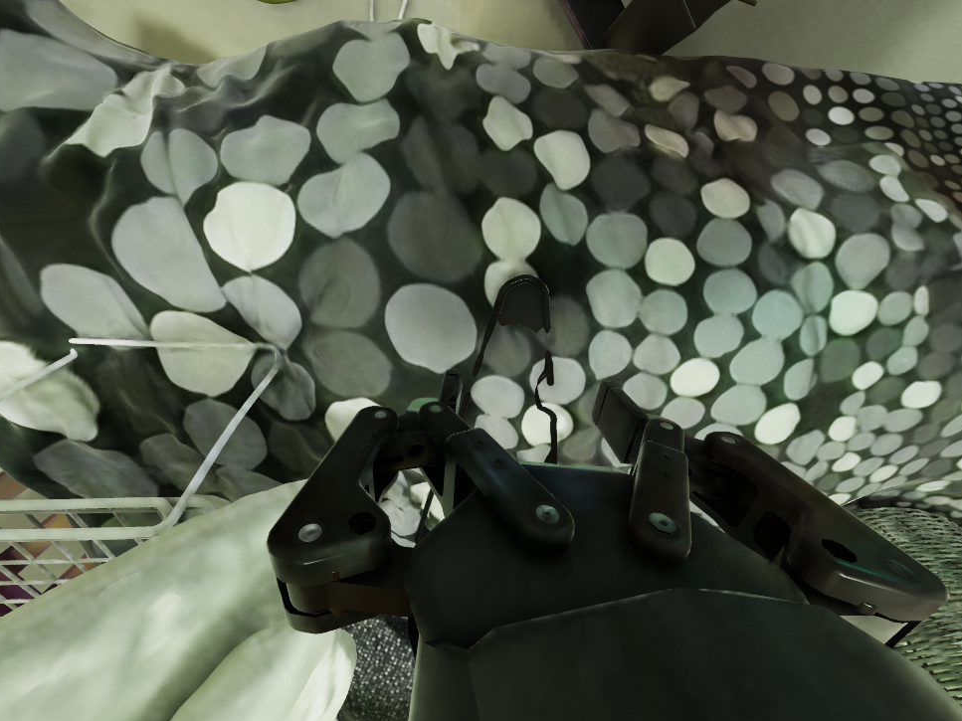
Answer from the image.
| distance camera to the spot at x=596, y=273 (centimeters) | 29.3 |
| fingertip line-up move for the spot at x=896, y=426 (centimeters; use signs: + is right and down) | (+39.5, +10.4) |
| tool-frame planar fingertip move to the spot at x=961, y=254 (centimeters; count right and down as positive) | (+39.5, -5.4) |
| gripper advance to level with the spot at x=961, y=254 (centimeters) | 15.6 |
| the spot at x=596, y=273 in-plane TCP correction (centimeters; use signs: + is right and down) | (+8.3, -3.7) |
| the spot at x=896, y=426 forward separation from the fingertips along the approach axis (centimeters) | 12.9 |
